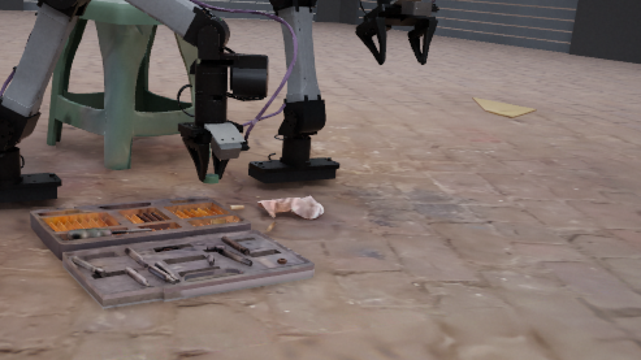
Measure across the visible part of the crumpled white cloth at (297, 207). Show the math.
Real size ≈ 11.6 cm
Edges: (261, 207), (322, 207)
Size in pixels = 322 - 261 = 61 px
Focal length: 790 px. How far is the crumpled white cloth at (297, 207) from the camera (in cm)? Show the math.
Depth = focal length · real size / size in pixels = 790 · 11.6 / 61 = 150.2 cm
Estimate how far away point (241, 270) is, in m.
1.163
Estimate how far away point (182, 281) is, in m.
1.108
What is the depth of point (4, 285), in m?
1.105
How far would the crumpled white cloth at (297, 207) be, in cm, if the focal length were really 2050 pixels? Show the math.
Depth = focal length · real size / size in pixels = 2050 · 11.6 / 61 = 389.8 cm
